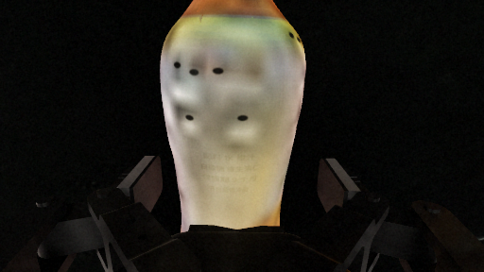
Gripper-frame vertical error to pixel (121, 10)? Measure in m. 0.084 metres up
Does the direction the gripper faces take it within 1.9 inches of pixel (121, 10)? No
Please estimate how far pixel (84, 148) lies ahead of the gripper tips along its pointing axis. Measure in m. Around 0.029 metres
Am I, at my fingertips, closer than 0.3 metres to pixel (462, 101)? Yes
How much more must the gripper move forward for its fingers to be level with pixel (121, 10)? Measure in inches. Around 1.1 inches
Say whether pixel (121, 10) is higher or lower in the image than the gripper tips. Higher
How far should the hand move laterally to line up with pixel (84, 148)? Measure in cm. 10.4 centimetres to the left
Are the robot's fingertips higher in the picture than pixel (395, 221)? Yes
